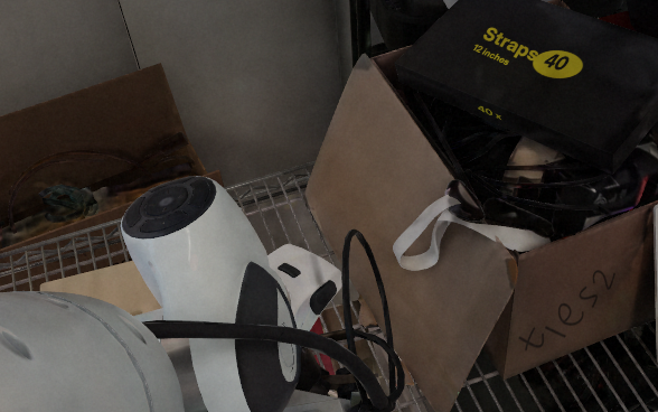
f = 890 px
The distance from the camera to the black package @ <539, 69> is 90.2 cm.
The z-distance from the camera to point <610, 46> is 89.9 cm.
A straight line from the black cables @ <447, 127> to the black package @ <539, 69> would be 11.9 cm long.
